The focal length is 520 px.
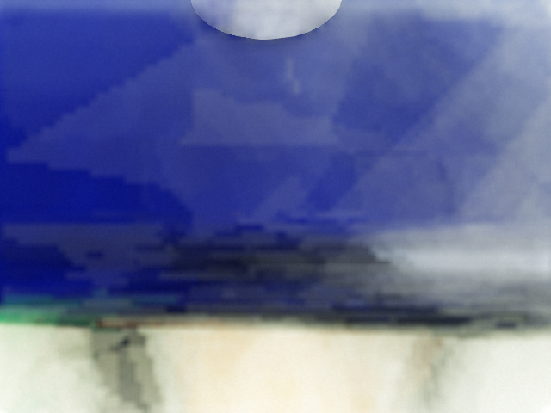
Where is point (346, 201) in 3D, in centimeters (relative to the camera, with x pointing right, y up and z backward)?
(0.3, 0.0, -2.3)

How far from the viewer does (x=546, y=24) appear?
31 millimetres

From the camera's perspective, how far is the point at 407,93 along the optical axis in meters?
0.027

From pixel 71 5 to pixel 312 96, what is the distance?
1.7 centimetres

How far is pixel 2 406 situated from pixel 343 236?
0.027 m

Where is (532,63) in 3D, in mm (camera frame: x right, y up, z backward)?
(14, 8, -29)

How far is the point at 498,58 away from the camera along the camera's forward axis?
0.029 m

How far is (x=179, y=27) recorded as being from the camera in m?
0.031

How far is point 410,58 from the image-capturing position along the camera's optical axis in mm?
29

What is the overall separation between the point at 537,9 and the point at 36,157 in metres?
0.030

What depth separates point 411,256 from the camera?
0.022 meters

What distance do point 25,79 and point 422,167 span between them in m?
0.021

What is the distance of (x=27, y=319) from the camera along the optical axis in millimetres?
23

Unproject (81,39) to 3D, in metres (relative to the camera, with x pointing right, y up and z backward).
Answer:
(-0.011, 0.010, -0.030)

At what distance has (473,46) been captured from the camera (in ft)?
0.098

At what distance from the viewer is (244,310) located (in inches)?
0.89
